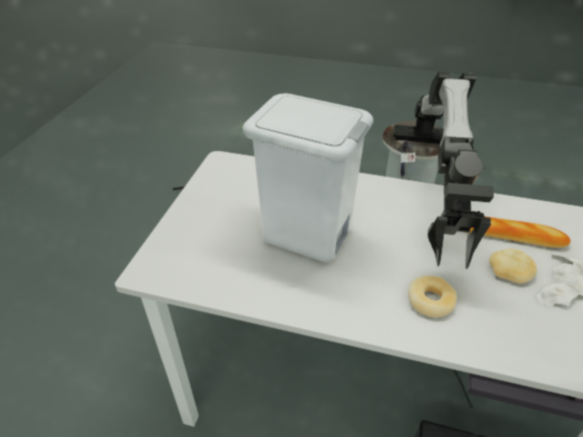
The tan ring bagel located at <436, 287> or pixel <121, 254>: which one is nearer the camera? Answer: the tan ring bagel located at <436, 287>
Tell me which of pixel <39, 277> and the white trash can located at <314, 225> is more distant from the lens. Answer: pixel <39, 277>
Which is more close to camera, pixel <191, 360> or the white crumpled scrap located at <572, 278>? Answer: the white crumpled scrap located at <572, 278>
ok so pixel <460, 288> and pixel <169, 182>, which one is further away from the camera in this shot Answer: pixel <169, 182>
